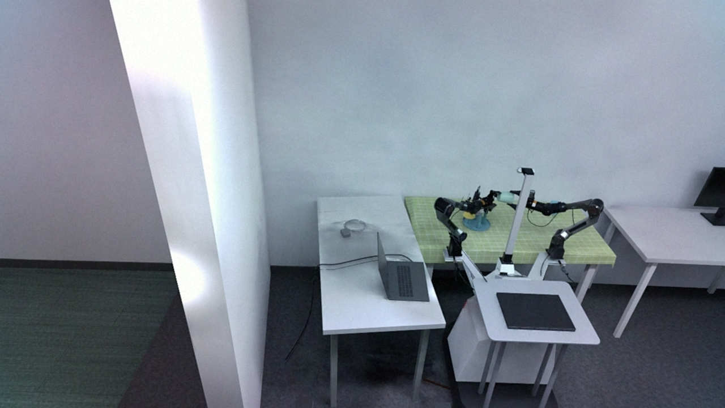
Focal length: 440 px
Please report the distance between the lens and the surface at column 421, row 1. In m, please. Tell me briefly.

It's about 2.49 m away.

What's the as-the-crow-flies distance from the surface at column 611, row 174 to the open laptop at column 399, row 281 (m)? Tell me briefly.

Close to 1.77 m.

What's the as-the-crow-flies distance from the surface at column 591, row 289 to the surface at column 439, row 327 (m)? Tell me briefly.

Estimated: 1.98 m.

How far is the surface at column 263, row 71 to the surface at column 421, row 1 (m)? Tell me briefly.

Around 1.02 m, point to point.

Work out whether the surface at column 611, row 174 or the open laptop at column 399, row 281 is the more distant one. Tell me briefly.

The surface at column 611, row 174, it's more distant.

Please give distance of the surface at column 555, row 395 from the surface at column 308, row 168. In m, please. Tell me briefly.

Around 2.14 m, point to point.

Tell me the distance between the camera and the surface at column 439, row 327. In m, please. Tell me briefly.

That's 2.18 m.

